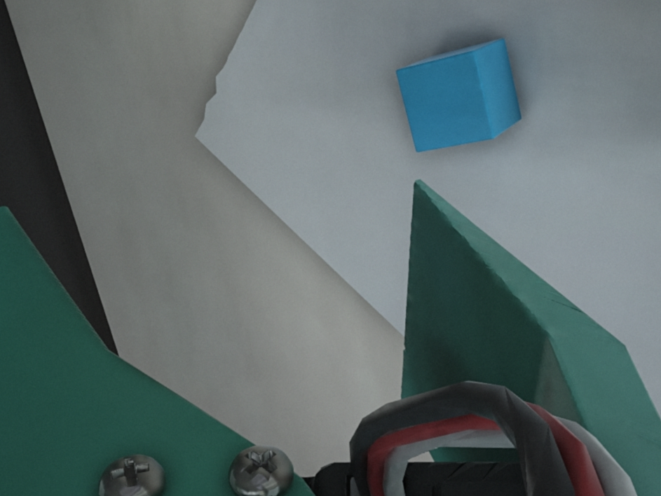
Question: Please report the distance between the lens and the blue cube @ (444, 103). (in cm)
Answer: 17.5 cm

Question: Along the optical axis, what's the offset from the spot at (638, 340) to the spot at (3, 193)? (in cm)
Answer: 8.9 cm

Question: Which is nearer to the camera, would you say: the spot at (549, 83) or the spot at (223, 211)?
Answer: the spot at (549, 83)

Question: How far is the spot at (573, 370) from where the picture was taken? (in cm)
Answer: 7.2 cm

Question: Camera distance of the spot at (334, 410)? (in cm)
Answer: 26.9 cm

Question: Please tell me the depth of the spot at (191, 128) as seen from the camera. (in cm)
Answer: 25.7 cm

